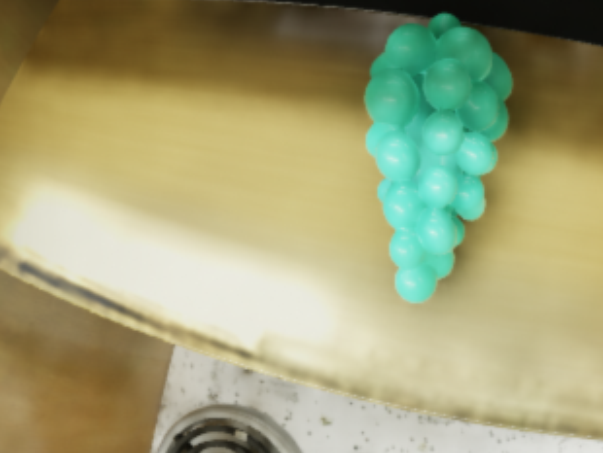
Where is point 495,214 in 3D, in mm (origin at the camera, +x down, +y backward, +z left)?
(-3, -148, -58)

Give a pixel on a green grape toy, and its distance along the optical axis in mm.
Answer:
(438, 96), 122 mm

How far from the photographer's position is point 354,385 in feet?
0.476

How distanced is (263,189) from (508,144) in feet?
0.266

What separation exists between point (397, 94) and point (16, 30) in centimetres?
20.6

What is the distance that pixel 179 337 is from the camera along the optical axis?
165mm

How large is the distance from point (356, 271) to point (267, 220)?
34 millimetres

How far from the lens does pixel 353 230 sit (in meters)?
0.160

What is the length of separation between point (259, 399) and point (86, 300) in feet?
0.814

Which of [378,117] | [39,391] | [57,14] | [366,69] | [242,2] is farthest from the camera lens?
[39,391]

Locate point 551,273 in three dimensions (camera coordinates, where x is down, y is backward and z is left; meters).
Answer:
(0.015, -0.138, -0.071)

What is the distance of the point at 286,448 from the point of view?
1.218 feet

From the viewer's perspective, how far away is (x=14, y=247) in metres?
0.198

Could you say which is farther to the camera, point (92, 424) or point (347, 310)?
point (92, 424)

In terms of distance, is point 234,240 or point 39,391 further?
point 39,391

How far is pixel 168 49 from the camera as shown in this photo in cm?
20.6

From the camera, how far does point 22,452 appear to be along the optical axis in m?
0.273

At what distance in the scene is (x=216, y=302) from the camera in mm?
165
